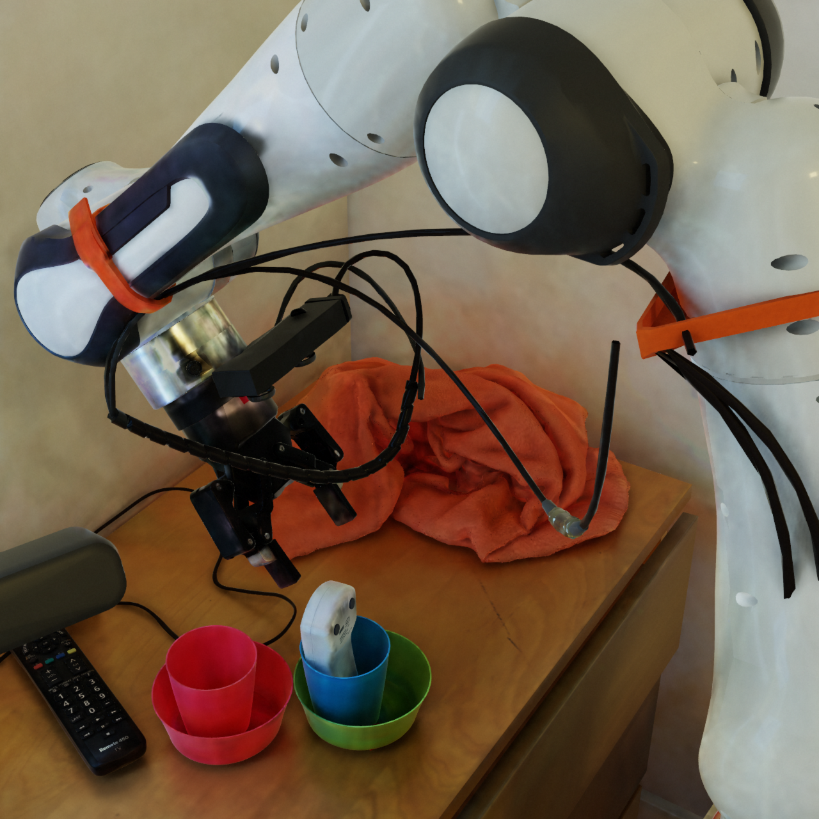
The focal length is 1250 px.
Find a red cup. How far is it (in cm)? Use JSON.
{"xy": [227, 681], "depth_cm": 109.9}
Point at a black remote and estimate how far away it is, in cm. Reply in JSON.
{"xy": [102, 720], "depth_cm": 106.5}
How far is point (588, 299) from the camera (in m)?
1.43
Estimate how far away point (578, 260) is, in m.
1.42
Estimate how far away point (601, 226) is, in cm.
54.5
